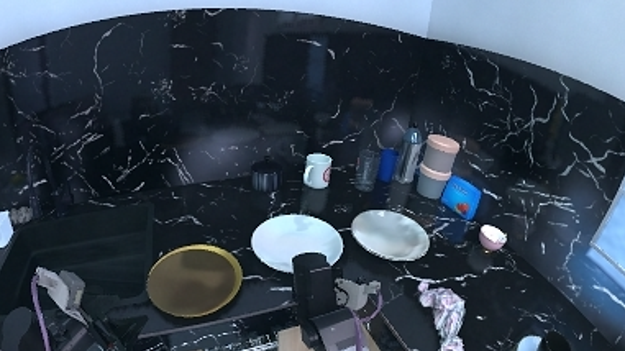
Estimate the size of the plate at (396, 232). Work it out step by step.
Physical span ≈ 23.1 cm
Opposite edges: (351, 225), (429, 245)
Span in the image = √((429 - 351)² + (245 - 225)²) = 81 px
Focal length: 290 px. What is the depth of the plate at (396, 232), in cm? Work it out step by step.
Depth = focal length · physical span / span in the image = 290 · 23.1 / 81 = 82.7 cm
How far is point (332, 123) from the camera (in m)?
1.091
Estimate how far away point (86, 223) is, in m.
0.763
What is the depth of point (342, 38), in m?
0.904
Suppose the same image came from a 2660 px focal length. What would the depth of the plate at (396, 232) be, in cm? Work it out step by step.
Depth = focal length · physical span / span in the image = 2660 · 23.1 / 81 = 758.6 cm
